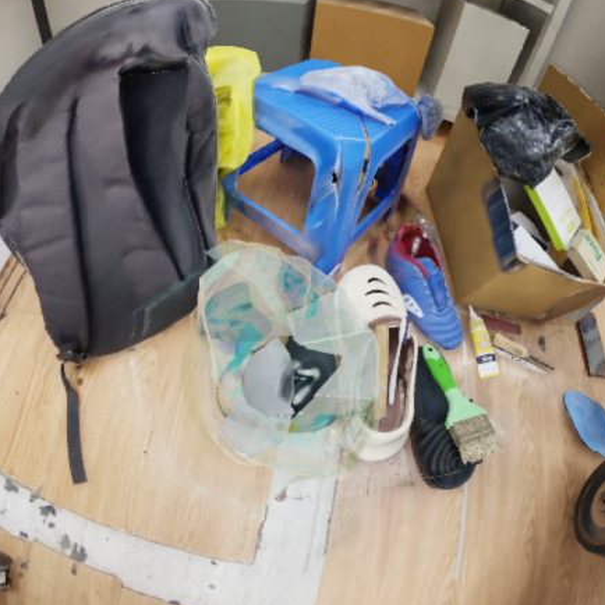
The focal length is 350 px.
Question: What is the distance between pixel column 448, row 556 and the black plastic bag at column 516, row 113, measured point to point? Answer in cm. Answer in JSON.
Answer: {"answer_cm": 63.6}

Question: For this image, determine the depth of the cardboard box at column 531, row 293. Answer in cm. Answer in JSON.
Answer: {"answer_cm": 49.7}

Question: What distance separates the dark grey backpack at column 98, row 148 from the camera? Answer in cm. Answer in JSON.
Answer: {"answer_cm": 30.0}

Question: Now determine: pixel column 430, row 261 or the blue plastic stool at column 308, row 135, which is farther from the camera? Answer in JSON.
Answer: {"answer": "pixel column 430, row 261"}

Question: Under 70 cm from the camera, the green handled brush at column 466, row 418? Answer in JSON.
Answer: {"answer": true}

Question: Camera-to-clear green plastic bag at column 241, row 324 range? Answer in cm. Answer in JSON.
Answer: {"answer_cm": 43.8}

